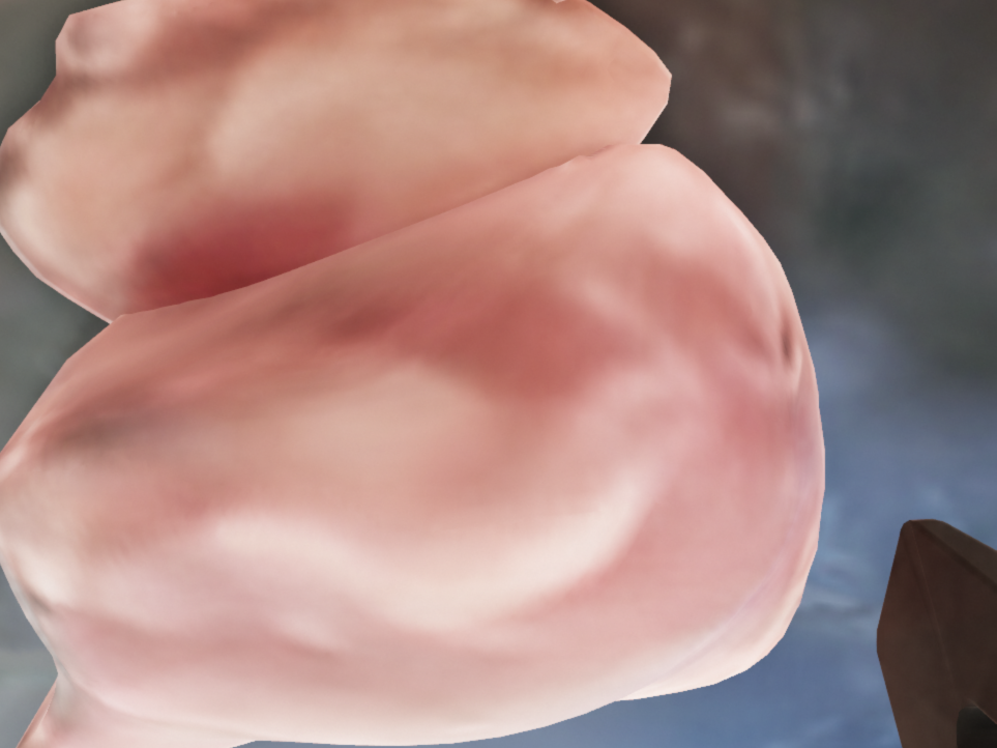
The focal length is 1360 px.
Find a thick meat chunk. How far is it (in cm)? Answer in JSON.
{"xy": [458, 407], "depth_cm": 8.4}
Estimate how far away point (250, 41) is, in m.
0.106
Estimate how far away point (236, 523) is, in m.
0.086
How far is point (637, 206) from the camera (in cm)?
9.2
